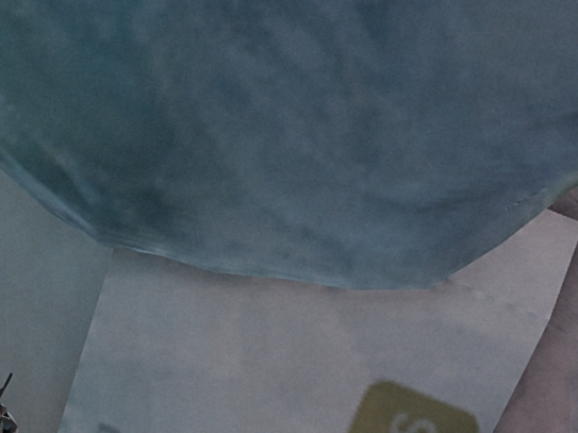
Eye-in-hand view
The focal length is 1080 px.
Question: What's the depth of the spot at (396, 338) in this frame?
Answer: Around 11.1 centimeters

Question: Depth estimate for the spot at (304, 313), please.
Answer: Around 11.3 centimeters

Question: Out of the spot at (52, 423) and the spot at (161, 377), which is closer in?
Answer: The spot at (161, 377)

